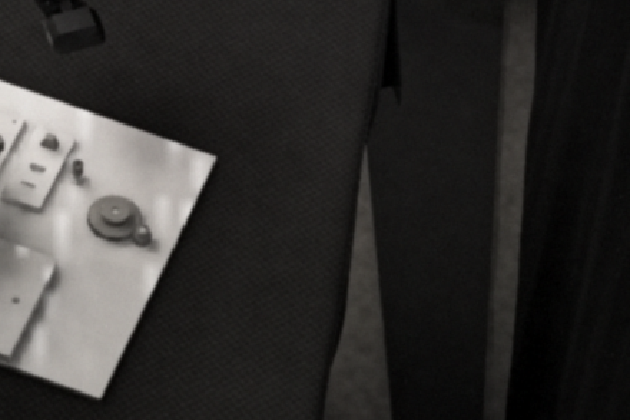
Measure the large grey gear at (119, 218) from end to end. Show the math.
True size ~ 6.3 cm
Endpoints: (87, 218), (141, 218)
Size in pixels = 141 - 87 = 54 px
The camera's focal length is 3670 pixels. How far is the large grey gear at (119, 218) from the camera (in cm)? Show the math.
Depth = focal length * true size / size in pixels = 3670 * 6.3 / 54 = 428.2 cm
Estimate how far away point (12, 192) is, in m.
4.29
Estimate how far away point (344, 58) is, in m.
4.49
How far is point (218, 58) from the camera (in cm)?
447.3
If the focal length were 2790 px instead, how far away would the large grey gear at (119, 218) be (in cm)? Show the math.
Depth = focal length * true size / size in pixels = 2790 * 6.3 / 54 = 325.5 cm
